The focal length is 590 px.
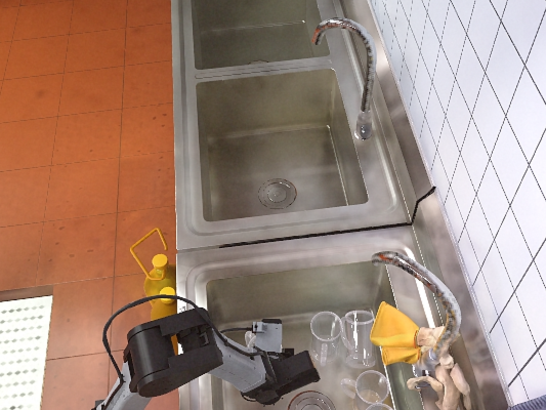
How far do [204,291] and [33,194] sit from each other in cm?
151.6

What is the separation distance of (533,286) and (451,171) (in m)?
0.363

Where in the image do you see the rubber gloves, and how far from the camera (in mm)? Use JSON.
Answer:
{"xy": [399, 336], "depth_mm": 1231}

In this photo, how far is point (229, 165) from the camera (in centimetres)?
186.7

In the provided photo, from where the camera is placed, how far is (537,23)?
30.63 inches

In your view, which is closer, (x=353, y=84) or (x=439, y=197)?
(x=439, y=197)

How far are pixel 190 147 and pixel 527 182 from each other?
3.108ft

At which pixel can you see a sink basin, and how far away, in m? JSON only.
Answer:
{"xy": [289, 281], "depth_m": 1.398}

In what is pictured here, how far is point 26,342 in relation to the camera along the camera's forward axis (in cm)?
215.0

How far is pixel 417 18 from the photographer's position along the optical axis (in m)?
1.294

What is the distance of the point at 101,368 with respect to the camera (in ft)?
6.825

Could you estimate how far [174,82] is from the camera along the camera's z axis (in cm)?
173.4

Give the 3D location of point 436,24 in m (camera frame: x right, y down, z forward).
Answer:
(0.324, -0.358, 1.172)

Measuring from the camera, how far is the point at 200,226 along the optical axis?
1440 mm

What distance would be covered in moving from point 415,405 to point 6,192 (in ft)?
6.639

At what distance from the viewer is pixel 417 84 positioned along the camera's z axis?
1.355 metres

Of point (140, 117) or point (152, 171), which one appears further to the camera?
point (140, 117)

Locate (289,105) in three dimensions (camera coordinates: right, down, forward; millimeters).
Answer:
(51, -313, 1857)

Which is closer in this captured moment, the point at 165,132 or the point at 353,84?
the point at 353,84
